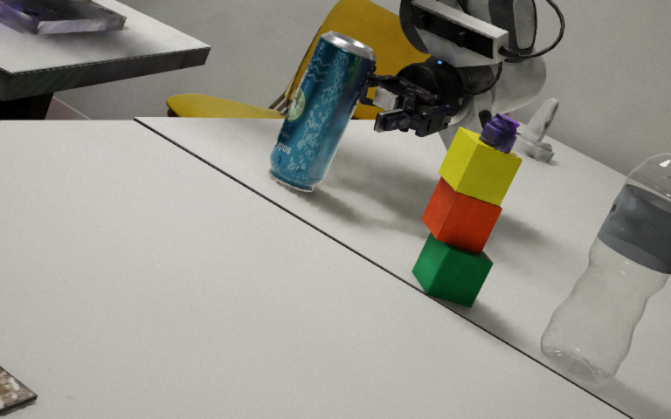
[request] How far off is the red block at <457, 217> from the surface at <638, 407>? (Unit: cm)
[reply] 23.4 cm
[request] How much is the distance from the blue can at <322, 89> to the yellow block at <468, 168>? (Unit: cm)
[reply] 20.7 cm
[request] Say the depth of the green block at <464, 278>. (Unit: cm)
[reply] 93.5 cm
